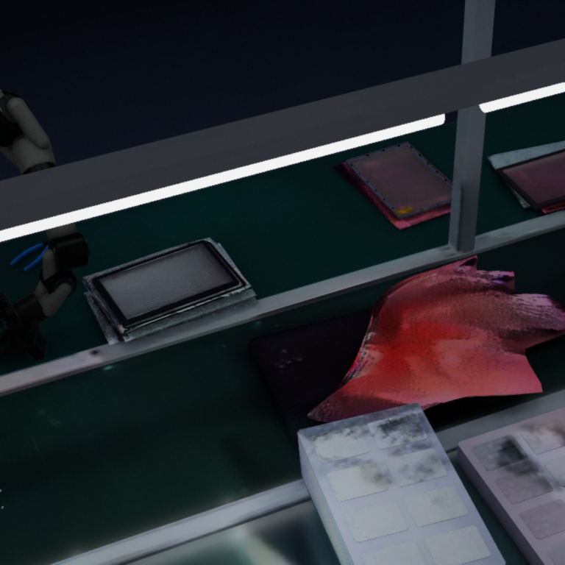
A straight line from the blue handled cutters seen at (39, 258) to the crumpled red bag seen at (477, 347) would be 0.9m long.
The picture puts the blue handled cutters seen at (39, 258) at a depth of 2.7m.
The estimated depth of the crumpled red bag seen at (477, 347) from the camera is 2.4m.
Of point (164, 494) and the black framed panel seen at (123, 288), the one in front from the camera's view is point (164, 494).
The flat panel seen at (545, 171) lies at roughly 2.9m from the camera.
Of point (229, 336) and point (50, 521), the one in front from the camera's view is point (50, 521).
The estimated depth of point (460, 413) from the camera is 2.4m.
